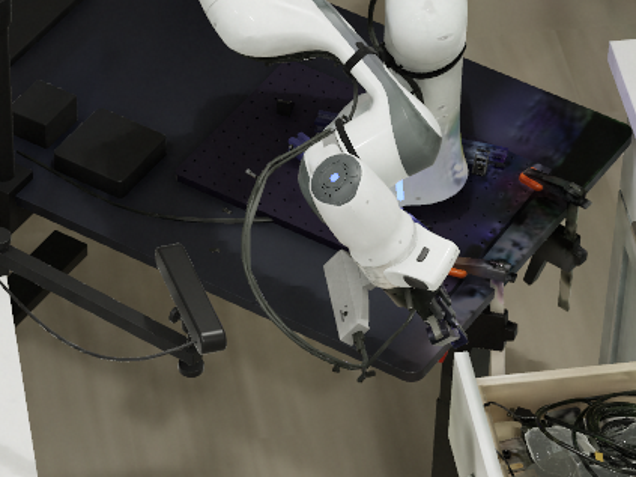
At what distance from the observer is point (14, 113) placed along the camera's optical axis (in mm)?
4923

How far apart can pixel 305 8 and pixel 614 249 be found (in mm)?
1046

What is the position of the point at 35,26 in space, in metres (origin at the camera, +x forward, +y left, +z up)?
(5.110, 0.419, 0.315)

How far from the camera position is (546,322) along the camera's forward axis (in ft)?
19.388

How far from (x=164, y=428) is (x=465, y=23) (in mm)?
1364

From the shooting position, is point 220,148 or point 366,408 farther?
point 366,408

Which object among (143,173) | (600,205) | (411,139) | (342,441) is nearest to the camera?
(411,139)

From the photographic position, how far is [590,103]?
6340mm

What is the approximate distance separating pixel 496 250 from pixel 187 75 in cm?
57.4

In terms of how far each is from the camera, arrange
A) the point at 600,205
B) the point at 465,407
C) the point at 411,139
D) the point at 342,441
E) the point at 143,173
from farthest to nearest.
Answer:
the point at 600,205 → the point at 342,441 → the point at 143,173 → the point at 465,407 → the point at 411,139

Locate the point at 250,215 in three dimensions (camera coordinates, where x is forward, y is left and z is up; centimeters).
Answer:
(426.6, 8.4, 2.8)

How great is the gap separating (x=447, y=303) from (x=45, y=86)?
2.823ft

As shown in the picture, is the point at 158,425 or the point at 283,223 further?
the point at 158,425

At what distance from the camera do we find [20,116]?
193.66 inches

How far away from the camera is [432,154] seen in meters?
4.261

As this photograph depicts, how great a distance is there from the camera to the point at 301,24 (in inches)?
168.77

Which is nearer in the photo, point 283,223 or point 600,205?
point 283,223

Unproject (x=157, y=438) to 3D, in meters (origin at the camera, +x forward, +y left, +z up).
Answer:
(5.683, 0.266, -0.330)

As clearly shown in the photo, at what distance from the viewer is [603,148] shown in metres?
4.952

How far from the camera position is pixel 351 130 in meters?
4.266

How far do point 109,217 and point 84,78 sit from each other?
0.302m

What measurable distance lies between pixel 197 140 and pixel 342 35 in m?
0.706

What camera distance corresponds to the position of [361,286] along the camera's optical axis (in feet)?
14.113
